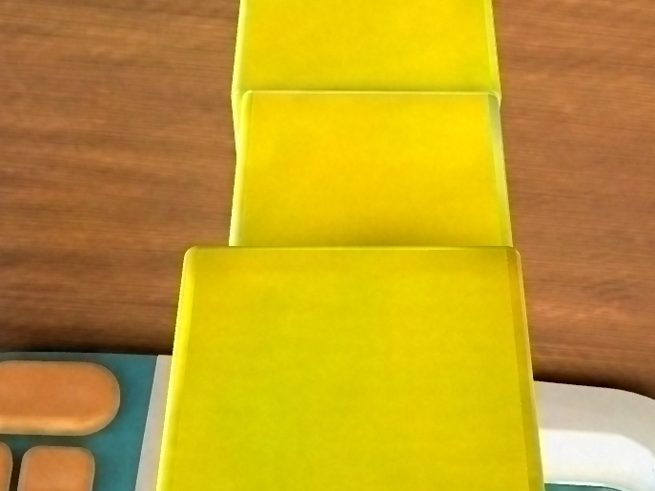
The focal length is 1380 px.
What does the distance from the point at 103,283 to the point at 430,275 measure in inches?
10.34

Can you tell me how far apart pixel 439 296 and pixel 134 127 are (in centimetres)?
22.0

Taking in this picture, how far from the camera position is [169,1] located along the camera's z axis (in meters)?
0.30

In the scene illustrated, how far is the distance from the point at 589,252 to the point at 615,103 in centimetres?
5.3

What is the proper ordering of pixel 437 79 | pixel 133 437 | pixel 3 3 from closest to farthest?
1. pixel 437 79
2. pixel 3 3
3. pixel 133 437

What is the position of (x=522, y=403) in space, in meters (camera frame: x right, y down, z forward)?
(0.015, 0.012, 0.108)

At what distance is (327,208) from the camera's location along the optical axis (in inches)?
5.59

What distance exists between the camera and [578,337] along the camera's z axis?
384 millimetres

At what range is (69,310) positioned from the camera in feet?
1.24

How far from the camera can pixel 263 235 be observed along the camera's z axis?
0.14 metres

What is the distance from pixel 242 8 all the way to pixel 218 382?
69 mm

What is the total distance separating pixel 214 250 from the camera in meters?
0.12

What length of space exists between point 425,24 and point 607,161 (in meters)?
0.18

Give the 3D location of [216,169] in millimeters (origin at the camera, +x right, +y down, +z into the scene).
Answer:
(-27, -19, 335)

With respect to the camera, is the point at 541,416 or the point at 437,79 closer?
the point at 437,79

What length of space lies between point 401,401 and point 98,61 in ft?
0.71

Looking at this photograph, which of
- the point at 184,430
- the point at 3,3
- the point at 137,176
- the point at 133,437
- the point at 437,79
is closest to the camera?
the point at 184,430

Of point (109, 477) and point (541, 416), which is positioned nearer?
point (109, 477)

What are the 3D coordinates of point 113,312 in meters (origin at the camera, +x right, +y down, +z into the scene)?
(-0.058, 0.018, 0.379)

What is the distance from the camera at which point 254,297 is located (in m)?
0.12

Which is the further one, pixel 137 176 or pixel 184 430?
pixel 137 176

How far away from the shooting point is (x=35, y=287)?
14.62 inches

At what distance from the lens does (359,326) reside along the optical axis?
0.11 m
